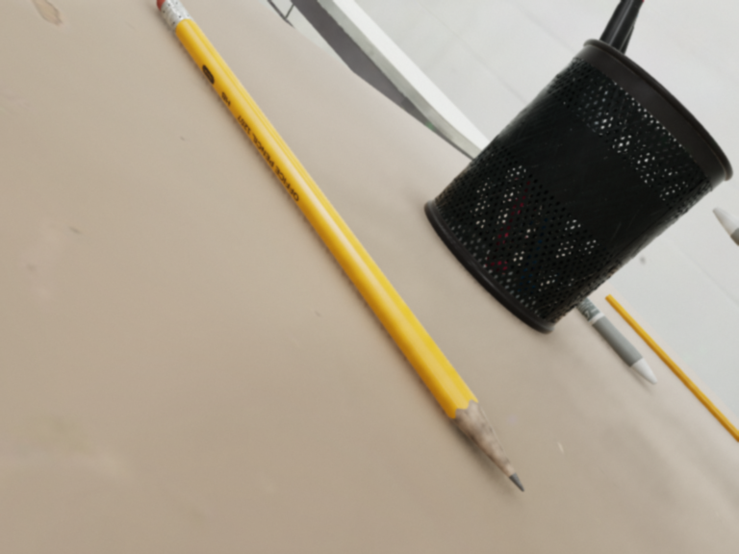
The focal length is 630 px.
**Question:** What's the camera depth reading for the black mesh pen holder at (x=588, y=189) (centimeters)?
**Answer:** 24.0 centimeters

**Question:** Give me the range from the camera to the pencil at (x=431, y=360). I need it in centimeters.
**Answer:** 13.9 centimeters

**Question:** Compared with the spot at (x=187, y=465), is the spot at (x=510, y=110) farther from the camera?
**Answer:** Yes

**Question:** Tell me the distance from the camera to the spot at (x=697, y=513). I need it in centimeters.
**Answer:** 24.1 centimeters

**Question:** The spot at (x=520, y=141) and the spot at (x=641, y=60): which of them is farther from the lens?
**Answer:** The spot at (x=641, y=60)

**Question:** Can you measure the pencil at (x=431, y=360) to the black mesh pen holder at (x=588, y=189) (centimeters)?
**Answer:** 13.3 centimeters

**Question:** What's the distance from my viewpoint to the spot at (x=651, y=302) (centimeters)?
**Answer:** 176.4 centimeters

